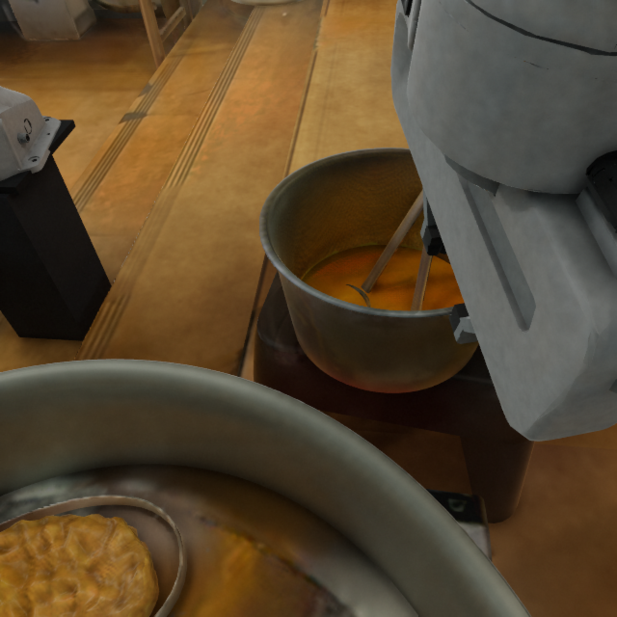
- Which sits further from the lens, the point at (605, 5) or the steel ladle at (413, 211)?
Options: the steel ladle at (413, 211) | the point at (605, 5)
- the steel ladle at (413, 211)
- how far behind the point at (13, 610), depth-wise, is the point at (342, 144)?
Options: 1361 millimetres | 775 millimetres
- 775 millimetres
- Distance from camera to the point at (365, 560) minus distance to the point at (600, 279): what is it?
Options: 288 millimetres | 147 millimetres
- 147 millimetres
- Quick one: depth of the point at (579, 254)?
Options: 34 millimetres | 146 millimetres | 303 millimetres | 71 millimetres
- 146 millimetres
- Determine the distance from the steel ladle at (413, 211) to the point at (579, 254).
Options: 281 millimetres | 141 millimetres | 71 millimetres | 559 millimetres
- 281 millimetres
